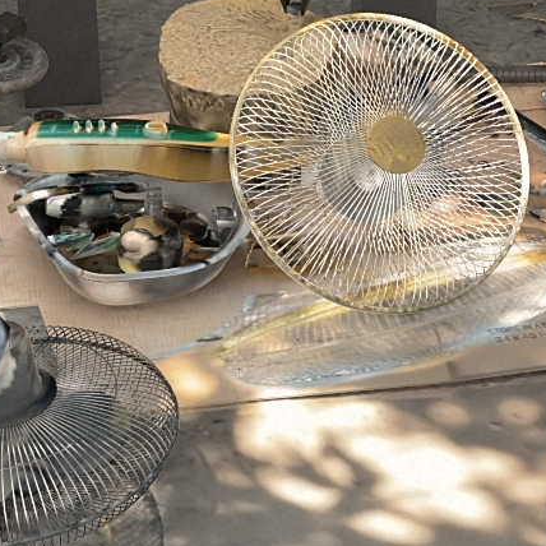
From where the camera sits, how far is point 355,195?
3733 mm

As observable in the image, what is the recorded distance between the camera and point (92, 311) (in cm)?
367.8

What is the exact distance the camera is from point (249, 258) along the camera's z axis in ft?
12.466

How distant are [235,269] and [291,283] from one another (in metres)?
0.103

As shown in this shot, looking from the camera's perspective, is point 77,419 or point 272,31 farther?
point 272,31

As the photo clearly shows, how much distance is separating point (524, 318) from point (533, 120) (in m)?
0.647

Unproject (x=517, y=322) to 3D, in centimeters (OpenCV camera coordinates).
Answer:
(38.2, 7.7, 361.0)

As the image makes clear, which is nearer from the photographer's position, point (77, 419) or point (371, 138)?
point (77, 419)

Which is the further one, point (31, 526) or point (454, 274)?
point (454, 274)

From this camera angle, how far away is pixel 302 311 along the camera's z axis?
3662 millimetres

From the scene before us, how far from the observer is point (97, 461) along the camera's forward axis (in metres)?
3.221

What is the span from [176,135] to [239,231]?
0.187 metres

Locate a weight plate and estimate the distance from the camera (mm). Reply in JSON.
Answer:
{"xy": [27, 60], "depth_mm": 3889}

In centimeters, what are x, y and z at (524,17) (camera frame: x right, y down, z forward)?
(49.7, -50.5, 454.1)

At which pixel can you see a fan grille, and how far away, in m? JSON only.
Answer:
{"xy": [355, 184], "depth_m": 3.726}

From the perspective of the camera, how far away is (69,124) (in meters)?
3.736

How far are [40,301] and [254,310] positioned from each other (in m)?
0.343

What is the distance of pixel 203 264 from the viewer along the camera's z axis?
361.8cm

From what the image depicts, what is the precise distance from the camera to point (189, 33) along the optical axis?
3967 mm
